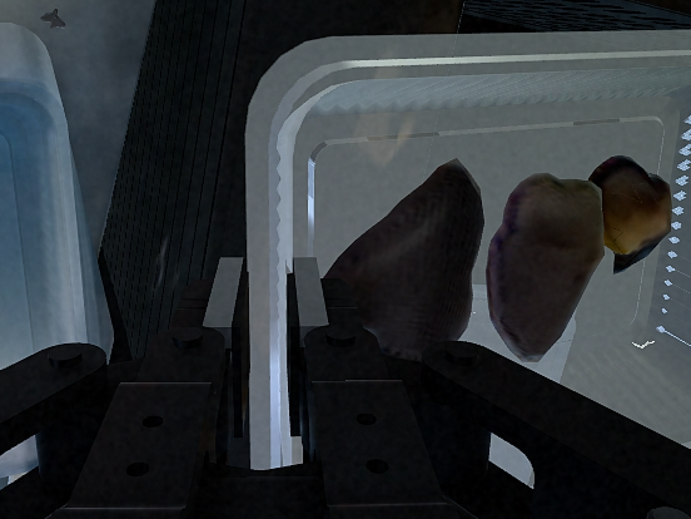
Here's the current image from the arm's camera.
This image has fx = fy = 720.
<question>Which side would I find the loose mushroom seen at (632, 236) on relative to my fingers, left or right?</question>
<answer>Right.</answer>
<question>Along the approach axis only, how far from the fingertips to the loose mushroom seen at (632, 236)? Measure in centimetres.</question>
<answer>5.6 centimetres.</answer>
